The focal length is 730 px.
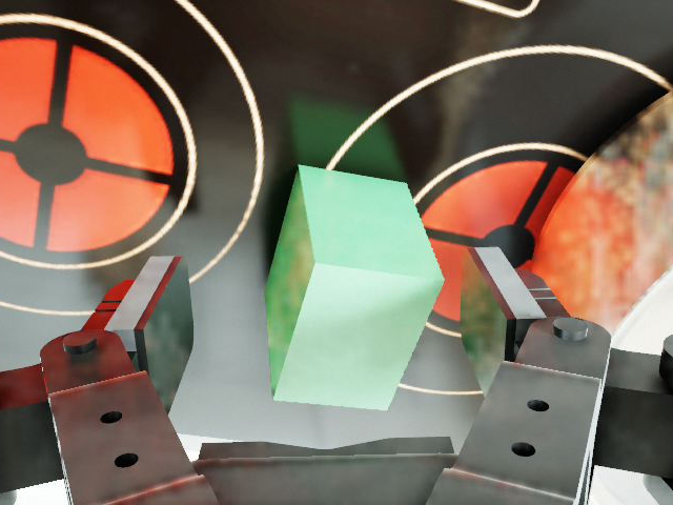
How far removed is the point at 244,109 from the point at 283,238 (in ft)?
0.104

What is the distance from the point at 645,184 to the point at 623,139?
0.054 ft

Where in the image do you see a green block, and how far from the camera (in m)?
(351, 344), 0.150 m

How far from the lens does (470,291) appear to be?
0.484 feet

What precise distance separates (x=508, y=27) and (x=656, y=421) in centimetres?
8.6

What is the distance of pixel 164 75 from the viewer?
149mm

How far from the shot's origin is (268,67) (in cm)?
15.1

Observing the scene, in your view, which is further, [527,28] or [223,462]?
[527,28]

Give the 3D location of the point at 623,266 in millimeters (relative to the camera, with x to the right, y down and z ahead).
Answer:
(57, 3, 144)

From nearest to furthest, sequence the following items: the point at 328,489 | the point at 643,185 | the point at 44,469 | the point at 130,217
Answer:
the point at 328,489 → the point at 44,469 → the point at 643,185 → the point at 130,217

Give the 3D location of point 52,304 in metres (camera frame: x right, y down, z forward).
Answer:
(-0.071, 0.013, 0.180)

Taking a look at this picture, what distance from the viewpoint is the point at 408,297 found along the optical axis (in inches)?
5.66

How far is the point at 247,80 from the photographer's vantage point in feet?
0.500

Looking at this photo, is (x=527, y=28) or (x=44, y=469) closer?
(x=44, y=469)

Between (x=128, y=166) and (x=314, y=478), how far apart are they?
0.329 feet

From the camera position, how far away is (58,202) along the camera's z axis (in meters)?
0.164

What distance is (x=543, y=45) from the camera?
0.156m

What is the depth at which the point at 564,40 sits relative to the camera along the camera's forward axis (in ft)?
0.513
